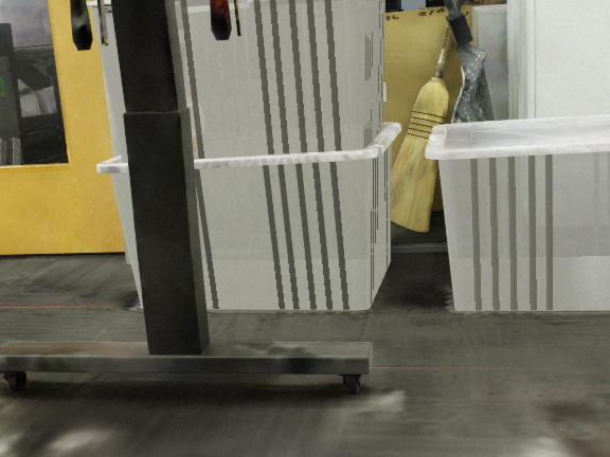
When you look at this photo, can you tell me which of the two, point (140, 87) or point (52, 256), is positioned farther away from the camera that took it?
Answer: Point (52, 256).
When you look at this photo, can you tell me which of the two, point (412, 360) or point (114, 3), is positioned farther away from the camera that took it?
Answer: Point (412, 360).
When you look at this photo, can you tell me which of the two, point (564, 354) or point (523, 416), is positioned farther away from the camera that took it?
Answer: Point (564, 354).
Q: distance between point (243, 408) and point (564, 354)?
Answer: Around 0.53 m.
Checking: how far is point (243, 408) from my camera right now?
Answer: Around 1.24 m.
